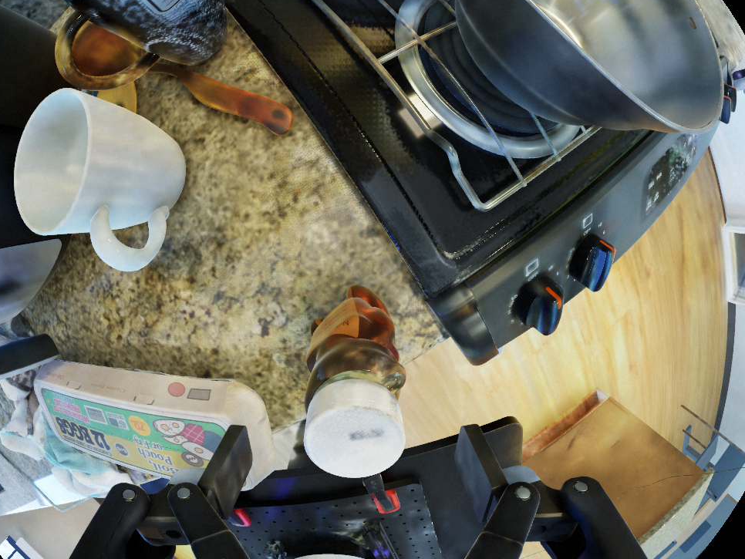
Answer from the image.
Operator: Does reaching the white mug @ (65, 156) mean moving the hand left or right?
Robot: Left.
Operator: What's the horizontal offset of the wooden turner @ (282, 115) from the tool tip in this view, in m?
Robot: Left 0.054 meters.
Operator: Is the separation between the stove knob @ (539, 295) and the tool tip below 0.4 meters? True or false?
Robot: True.
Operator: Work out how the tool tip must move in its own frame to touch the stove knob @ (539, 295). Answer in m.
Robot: Right 0.157 meters; up 0.030 meters; forward 0.112 meters.
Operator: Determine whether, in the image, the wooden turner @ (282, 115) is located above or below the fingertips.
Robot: Above.
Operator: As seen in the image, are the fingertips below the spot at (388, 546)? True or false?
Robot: False.
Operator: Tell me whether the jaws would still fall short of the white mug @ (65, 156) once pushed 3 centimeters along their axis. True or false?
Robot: True.
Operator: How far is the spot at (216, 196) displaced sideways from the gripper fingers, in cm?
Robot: Left 11.1 centimeters.
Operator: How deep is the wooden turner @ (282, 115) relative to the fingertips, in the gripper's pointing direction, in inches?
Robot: Approx. 4.9 inches.
